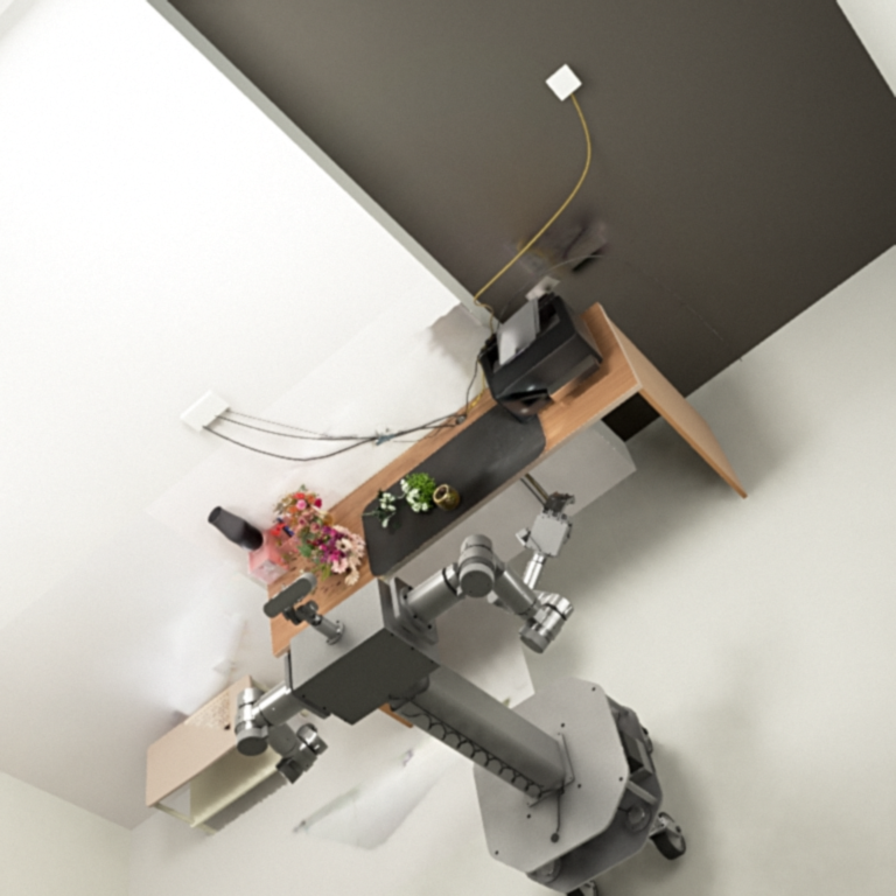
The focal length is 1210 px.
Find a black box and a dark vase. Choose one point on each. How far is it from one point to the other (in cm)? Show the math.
Black box: pixel (548, 359), depth ≈ 390.1 cm
Dark vase: pixel (250, 538), depth ≈ 447.4 cm
Offset in the image plane ≈ 122.3 cm
Depth offset = 447.4 − 390.1 = 57.3 cm
Distance = √(offset in the image plane² + depth offset²) = √(122.3² + 57.3²) = 135.1 cm
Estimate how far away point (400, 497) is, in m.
4.24
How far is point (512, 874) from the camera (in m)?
4.01
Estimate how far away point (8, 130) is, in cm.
346.9
